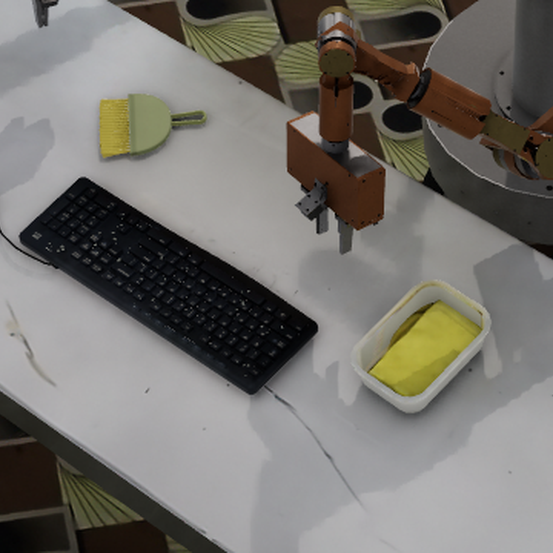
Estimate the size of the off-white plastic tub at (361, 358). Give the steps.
Physical size ≈ 18.1 cm
Opposite edges: (374, 391), (468, 297)
Apparent size = √((468 − 374)² + (391 − 297)²) = 133 px
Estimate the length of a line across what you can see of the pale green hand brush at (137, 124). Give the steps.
Physical size ≈ 15.6 cm
Opposite edges: (100, 126), (205, 121)
Apparent size = √((205 − 100)² + (126 − 121)²) = 105 px
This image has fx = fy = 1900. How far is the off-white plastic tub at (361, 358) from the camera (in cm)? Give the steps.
Depth = focal length × physical size ÷ apparent size = 1900 × 18.1 ÷ 133 = 258.6 cm
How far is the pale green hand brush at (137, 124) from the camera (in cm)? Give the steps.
Depth = focal length × physical size ÷ apparent size = 1900 × 15.6 ÷ 105 = 282.3 cm
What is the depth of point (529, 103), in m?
3.477
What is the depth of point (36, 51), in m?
2.928
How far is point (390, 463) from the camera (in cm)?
247.2
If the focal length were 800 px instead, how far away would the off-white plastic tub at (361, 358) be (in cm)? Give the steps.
Depth = focal length × physical size ÷ apparent size = 800 × 18.1 ÷ 133 = 108.9 cm
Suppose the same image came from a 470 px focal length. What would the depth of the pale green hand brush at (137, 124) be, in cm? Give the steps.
Depth = focal length × physical size ÷ apparent size = 470 × 15.6 ÷ 105 = 69.8 cm
